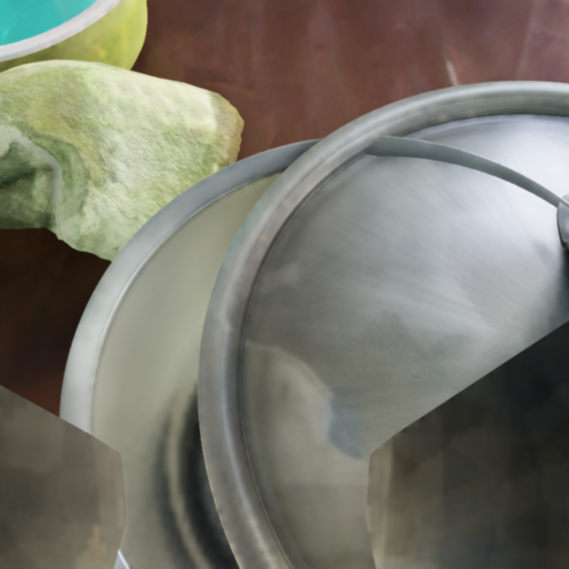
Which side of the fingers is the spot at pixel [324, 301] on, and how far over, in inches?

0.7 inches to the right.

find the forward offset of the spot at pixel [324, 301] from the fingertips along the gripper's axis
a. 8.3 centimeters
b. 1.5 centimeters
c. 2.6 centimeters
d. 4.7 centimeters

a

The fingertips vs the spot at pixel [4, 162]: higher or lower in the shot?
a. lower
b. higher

a

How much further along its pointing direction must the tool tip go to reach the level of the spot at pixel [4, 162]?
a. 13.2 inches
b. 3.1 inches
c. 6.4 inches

c

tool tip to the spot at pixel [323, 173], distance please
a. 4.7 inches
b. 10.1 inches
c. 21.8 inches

a

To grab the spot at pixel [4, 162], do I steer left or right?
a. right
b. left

b

